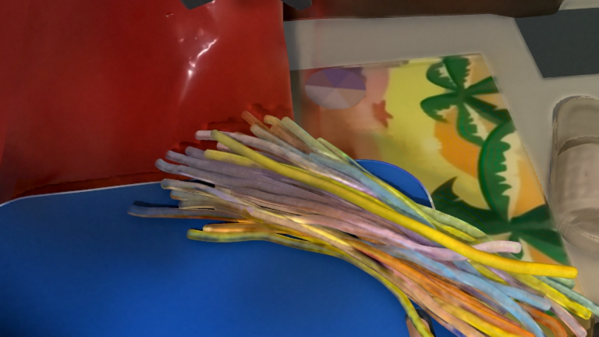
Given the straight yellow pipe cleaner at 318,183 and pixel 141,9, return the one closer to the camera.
The straight yellow pipe cleaner at 318,183.

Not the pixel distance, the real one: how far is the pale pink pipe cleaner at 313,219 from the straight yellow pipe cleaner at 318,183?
2.9 cm.

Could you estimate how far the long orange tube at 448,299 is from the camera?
67.8 cm.

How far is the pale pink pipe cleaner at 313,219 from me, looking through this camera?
73.6 cm.

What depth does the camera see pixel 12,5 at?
90.3 cm.

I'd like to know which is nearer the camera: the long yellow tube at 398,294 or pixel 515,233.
The long yellow tube at 398,294.

